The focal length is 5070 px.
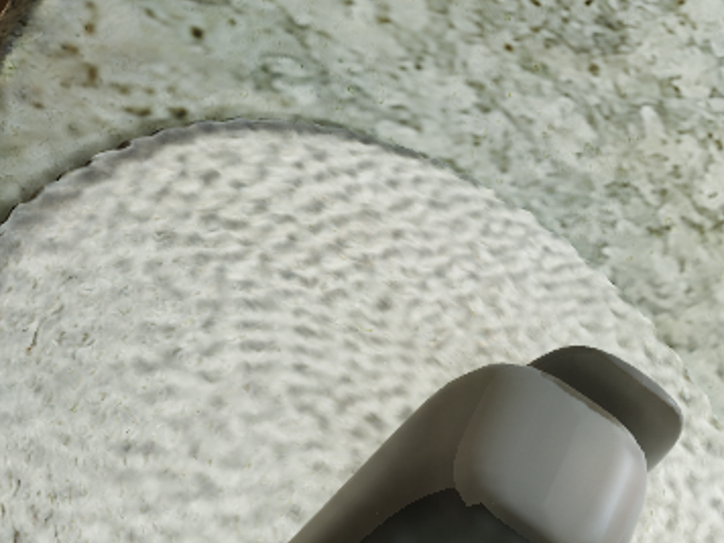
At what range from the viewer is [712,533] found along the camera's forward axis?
7.100 ft

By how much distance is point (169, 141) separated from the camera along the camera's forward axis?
2.123 meters

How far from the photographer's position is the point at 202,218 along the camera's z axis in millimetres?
2111

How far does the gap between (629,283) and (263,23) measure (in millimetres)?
197

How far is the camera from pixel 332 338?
2115 millimetres

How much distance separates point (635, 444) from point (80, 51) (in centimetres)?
61.1

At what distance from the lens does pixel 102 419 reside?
2040 mm

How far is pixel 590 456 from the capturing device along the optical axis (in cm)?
155.5

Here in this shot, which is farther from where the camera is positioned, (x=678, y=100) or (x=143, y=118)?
(x=678, y=100)

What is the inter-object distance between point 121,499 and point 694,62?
16.03 inches

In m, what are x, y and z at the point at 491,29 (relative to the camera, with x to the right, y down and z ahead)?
(0.057, -0.107, 2.243)

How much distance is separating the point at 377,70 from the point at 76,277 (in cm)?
20.3

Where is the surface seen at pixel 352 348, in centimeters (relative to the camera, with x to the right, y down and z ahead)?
(-0.4, 3.2, 211.7)

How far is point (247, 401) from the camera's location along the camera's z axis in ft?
6.820

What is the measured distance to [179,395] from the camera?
206.4cm

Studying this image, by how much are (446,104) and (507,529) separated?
69.5cm

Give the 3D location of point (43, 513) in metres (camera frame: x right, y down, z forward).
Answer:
(-0.126, 0.096, 2.006)

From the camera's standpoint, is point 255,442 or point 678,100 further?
point 678,100

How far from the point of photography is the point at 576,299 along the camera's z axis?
2188 millimetres

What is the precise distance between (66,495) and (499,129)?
0.309m
